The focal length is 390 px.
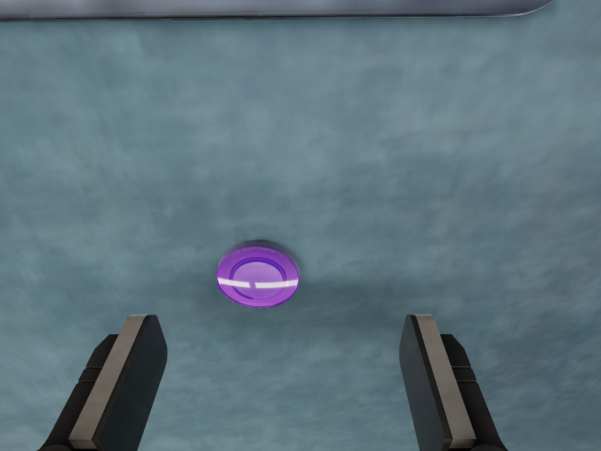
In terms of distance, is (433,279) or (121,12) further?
(433,279)

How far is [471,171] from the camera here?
124 mm

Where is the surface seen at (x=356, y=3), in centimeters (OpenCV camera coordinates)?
(1.3, -5.2, 9.1)

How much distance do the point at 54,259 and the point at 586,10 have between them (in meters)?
0.18

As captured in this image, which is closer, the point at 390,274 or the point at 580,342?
the point at 390,274

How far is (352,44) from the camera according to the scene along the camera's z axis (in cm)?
10.2

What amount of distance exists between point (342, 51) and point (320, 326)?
11.0 cm

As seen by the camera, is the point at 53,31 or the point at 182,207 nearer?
the point at 53,31

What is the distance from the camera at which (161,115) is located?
0.11m

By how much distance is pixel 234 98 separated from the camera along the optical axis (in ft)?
0.36

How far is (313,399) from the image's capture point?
202 mm

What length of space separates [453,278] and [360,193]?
5.5 cm

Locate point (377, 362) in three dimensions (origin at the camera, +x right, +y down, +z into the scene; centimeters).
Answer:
(3.6, 6.4, 18.4)

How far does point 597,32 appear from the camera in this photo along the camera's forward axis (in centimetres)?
10.0

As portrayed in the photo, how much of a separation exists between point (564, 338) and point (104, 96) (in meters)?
0.20

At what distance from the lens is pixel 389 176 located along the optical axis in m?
0.12

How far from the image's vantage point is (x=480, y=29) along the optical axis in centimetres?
10.0
